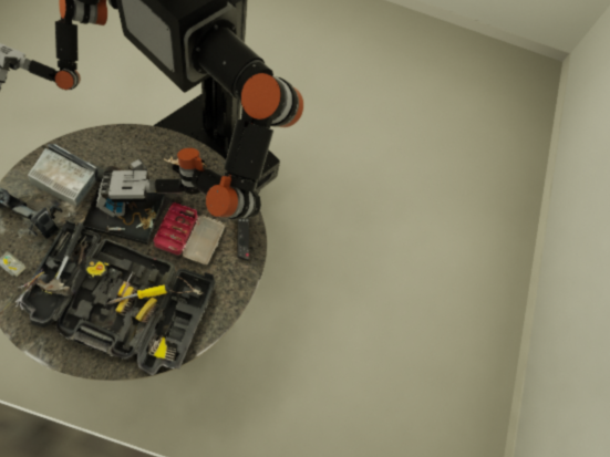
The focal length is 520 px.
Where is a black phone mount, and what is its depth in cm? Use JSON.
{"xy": [48, 221], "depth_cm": 169.7}
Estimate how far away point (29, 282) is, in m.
1.618
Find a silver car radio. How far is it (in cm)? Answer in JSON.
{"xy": [79, 175], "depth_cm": 176.9}
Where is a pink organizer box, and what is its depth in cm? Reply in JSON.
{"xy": [197, 248], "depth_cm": 177.8}
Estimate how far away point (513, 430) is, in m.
2.414
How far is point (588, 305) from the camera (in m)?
2.182
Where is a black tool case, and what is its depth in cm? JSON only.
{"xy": [176, 323], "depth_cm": 165.9}
